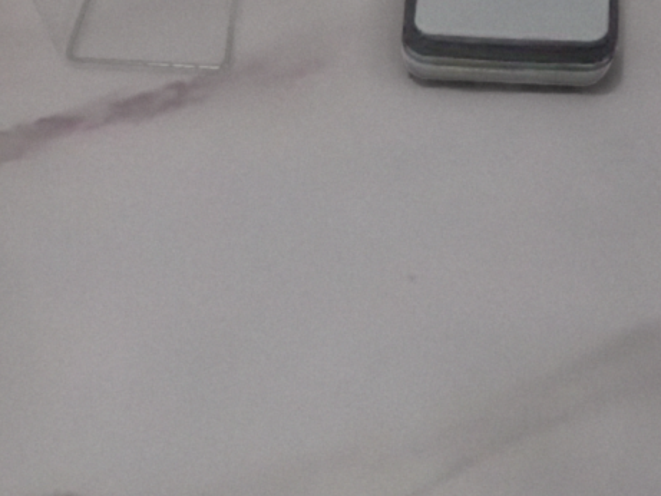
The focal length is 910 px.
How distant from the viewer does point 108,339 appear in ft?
1.45

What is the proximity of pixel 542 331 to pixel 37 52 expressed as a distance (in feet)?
1.11

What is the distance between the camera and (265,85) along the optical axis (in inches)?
20.77

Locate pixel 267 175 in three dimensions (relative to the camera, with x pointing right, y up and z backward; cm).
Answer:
(-3.4, 3.8, -49.1)

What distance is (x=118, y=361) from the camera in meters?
0.43

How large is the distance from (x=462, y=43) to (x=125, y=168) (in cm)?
19.4

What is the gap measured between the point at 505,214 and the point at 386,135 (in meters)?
0.08

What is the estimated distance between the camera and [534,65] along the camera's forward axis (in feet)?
1.63

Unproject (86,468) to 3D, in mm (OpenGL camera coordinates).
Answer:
(-110, -100, -405)

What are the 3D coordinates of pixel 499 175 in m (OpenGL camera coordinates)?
(0.088, 0.037, -0.481)

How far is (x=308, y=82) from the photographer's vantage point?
527mm

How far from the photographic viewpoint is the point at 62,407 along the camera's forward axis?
422mm

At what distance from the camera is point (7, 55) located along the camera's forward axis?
55.5 cm

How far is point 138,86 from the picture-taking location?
534mm

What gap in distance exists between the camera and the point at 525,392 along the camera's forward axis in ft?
1.35

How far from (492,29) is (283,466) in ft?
0.85
